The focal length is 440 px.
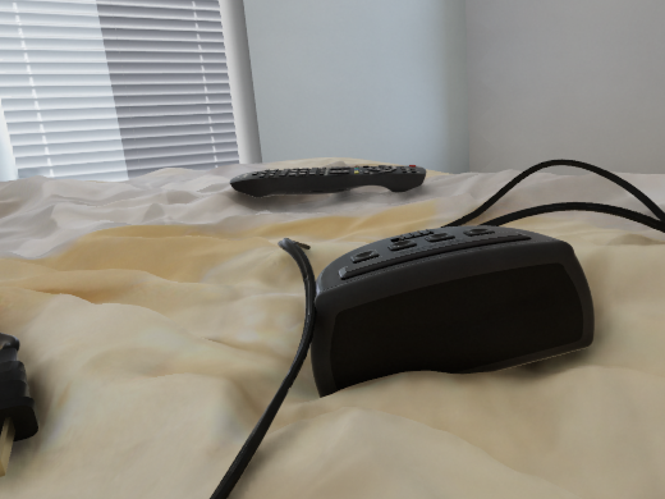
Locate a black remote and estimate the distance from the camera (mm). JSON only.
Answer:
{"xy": [393, 179], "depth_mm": 448}

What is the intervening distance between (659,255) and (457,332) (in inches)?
3.61

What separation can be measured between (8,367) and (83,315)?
3.8cm

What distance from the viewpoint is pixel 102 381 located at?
147mm

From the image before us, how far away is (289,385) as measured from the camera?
11.3cm

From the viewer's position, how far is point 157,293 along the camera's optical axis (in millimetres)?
225

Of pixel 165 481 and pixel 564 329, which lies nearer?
pixel 165 481

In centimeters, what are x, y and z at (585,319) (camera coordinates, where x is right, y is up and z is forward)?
(8.7, -2.4, 14.7)

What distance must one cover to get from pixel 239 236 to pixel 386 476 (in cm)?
29.9

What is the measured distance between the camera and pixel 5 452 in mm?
131

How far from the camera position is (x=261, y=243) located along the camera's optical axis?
271 millimetres

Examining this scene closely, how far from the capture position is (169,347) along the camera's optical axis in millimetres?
165

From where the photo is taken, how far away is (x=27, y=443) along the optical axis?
147 mm

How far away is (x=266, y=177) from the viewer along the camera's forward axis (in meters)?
0.459

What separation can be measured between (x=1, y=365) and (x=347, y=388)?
0.380 ft

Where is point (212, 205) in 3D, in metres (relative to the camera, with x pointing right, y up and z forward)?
(-0.122, 0.046, 0.459)

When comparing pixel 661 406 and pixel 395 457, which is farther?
pixel 661 406

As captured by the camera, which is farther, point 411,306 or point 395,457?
point 411,306
